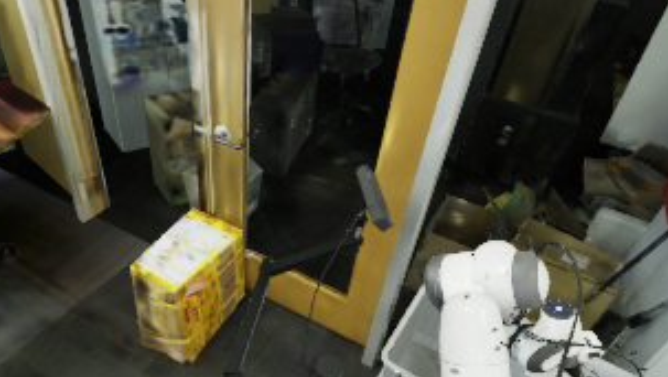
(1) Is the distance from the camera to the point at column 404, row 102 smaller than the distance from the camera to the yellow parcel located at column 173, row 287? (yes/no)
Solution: yes
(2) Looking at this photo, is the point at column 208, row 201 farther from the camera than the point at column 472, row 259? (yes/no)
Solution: yes
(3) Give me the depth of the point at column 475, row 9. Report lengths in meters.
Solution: 1.23 m
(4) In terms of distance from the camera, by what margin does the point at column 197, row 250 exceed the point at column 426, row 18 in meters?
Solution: 0.59 m
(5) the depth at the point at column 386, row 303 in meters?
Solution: 1.89 m
